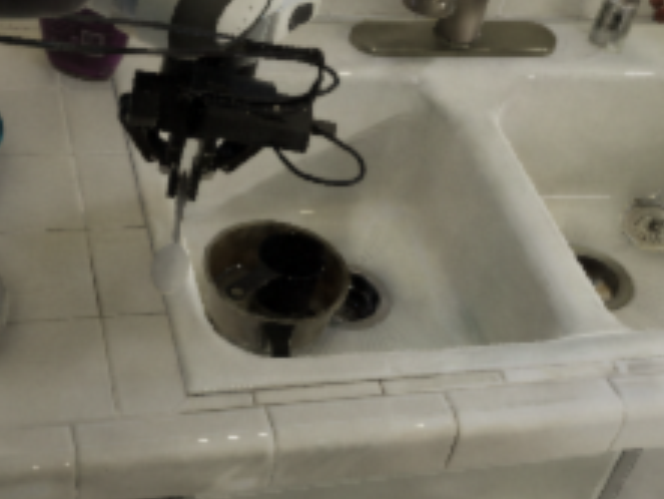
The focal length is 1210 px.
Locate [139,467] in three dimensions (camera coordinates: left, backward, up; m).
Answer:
(0.149, -0.927, -0.168)

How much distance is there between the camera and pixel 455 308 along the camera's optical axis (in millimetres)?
1390

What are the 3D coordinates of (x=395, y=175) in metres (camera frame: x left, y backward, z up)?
(-0.077, -1.485, 0.090)

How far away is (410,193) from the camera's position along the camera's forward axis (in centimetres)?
149.0

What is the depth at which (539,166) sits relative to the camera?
1.550 metres

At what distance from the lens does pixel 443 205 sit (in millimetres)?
1430

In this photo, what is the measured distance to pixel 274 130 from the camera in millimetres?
889

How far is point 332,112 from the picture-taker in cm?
140.3

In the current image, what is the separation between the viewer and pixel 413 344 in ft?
4.451

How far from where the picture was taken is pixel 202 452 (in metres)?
0.940

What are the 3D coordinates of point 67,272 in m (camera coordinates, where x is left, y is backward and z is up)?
(0.233, -1.056, -0.020)

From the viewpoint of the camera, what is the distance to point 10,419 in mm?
927
